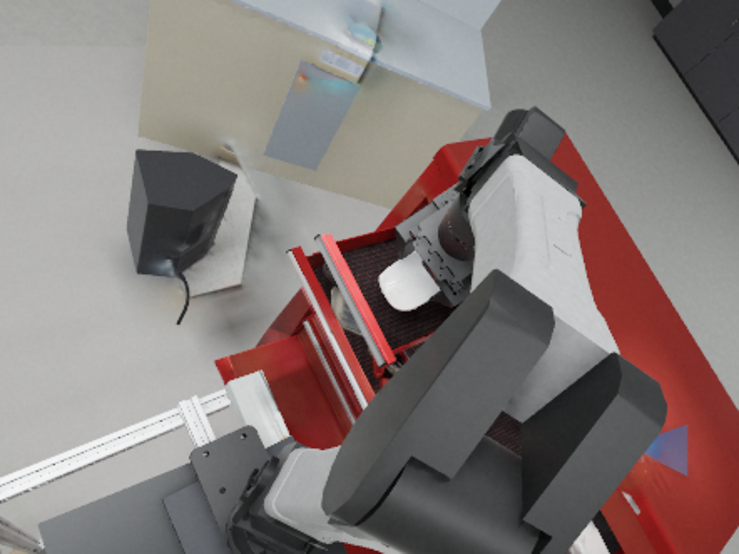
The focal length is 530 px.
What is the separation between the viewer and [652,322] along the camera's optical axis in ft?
2.29

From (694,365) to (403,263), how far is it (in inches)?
17.37

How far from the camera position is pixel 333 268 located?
0.62m

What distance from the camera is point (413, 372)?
21.8 centimetres

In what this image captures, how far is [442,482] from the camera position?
201 mm

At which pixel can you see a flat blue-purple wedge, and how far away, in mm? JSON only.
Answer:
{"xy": [676, 459], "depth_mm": 595}

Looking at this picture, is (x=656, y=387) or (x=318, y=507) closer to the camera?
(x=656, y=387)

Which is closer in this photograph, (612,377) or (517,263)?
(612,377)

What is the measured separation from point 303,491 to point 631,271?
0.58 metres

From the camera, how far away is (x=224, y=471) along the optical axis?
0.54m

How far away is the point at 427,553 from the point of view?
0.21 meters

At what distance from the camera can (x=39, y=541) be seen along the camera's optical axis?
112.1 cm

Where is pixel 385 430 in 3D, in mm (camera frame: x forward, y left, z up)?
(206, -7, -61)

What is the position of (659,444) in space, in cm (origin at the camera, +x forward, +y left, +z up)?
(59.5, -35.0, -20.2)

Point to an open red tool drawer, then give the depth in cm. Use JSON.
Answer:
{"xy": [343, 347], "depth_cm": 62.7}

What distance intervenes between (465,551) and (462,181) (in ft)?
0.93

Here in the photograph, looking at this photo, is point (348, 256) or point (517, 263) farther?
point (348, 256)

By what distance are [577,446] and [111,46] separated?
2050 mm

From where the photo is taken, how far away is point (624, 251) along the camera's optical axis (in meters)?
0.74
